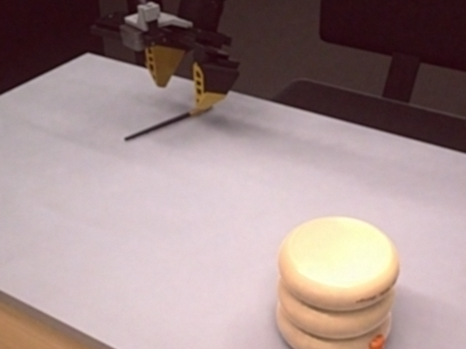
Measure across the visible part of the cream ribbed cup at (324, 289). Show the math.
Physical span ≈ 10.2 cm
Edges: (277, 289), (394, 291)
Apparent span = sqrt((394 - 277)^2 + (291 - 289)^2) = 117 px
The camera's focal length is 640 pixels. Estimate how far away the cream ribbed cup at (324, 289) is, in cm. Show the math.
Depth = focal length * physical span / apparent span = 640 * 10.2 / 117 = 55.8 cm
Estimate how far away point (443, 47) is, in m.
1.310
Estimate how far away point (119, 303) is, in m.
0.628
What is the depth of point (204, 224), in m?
0.729
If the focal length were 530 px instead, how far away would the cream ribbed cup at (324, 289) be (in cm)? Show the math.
Depth = focal length * physical span / apparent span = 530 * 10.2 / 117 = 46.2 cm
